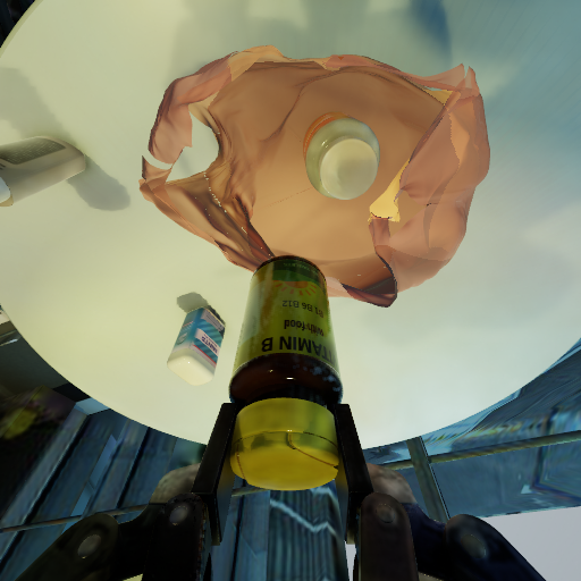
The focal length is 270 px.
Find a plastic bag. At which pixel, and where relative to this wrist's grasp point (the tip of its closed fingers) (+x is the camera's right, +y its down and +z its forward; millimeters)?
(269,135), offset (-17, -193, 127)

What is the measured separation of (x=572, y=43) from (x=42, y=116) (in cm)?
45.7

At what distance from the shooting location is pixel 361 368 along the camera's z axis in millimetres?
493

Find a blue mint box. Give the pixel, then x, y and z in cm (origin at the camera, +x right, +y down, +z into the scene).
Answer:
(194, 342), at (-12.1, 6.5, 34.1)

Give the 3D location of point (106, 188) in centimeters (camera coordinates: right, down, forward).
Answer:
(-19.6, -10.8, 28.9)

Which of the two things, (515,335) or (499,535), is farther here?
(515,335)

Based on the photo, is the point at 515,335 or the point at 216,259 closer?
the point at 216,259

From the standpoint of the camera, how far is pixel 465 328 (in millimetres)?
428

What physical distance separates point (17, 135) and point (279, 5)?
265 millimetres

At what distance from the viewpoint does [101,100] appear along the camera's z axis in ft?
0.789

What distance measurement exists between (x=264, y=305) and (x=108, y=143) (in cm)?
25.8

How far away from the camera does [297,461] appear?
0.088 m

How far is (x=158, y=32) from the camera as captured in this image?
213 millimetres

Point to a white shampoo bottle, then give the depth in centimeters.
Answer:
(50, 158), 23.3 centimeters

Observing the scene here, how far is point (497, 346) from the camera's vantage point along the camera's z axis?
45.7 centimetres

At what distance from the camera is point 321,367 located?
0.344ft

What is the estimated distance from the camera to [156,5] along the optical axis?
20.4 centimetres

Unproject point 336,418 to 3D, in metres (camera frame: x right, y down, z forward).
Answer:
(0.017, 0.048, 0.102)

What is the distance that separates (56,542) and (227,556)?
1.723 metres

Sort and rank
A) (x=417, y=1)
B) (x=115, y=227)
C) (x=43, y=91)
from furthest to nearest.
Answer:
(x=115, y=227) > (x=43, y=91) > (x=417, y=1)
